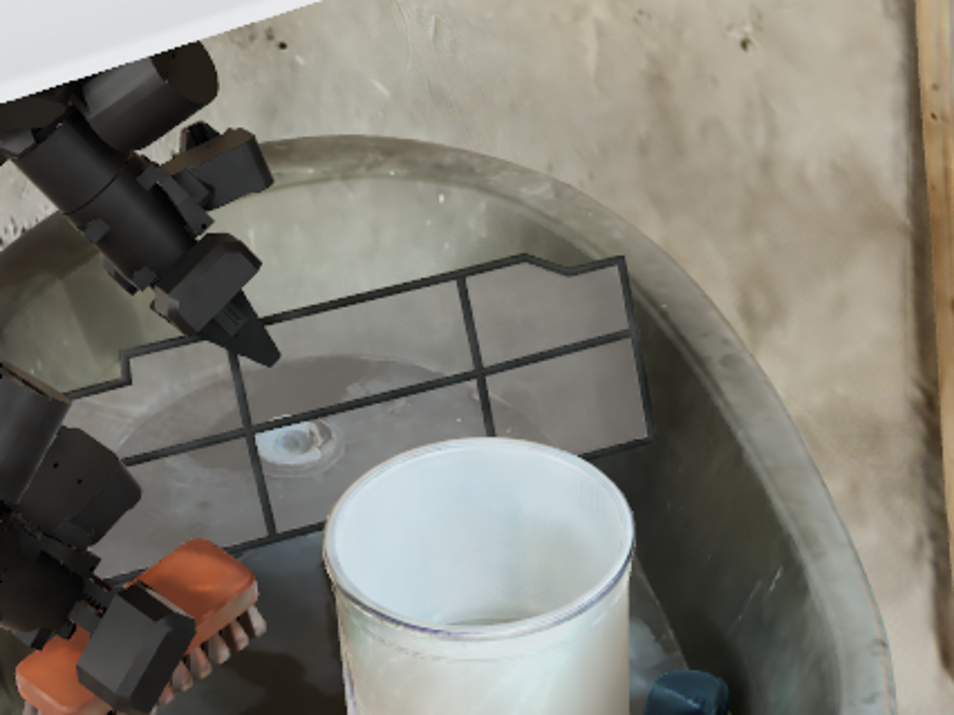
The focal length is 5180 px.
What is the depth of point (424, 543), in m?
3.06
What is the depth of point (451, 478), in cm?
303.6
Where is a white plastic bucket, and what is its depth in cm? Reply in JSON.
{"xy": [417, 554], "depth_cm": 306.1}
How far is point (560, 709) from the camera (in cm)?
295.7
